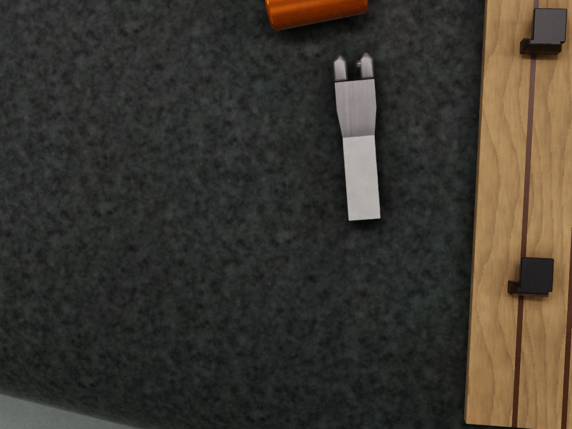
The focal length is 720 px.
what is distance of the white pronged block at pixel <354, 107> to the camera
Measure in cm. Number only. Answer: 22.7
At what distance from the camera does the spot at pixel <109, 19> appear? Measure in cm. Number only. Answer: 24.3
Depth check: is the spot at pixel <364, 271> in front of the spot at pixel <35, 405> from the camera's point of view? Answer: Yes
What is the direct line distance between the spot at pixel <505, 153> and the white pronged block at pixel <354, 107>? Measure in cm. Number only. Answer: 4.9
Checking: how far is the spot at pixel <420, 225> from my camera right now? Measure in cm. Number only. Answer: 23.2
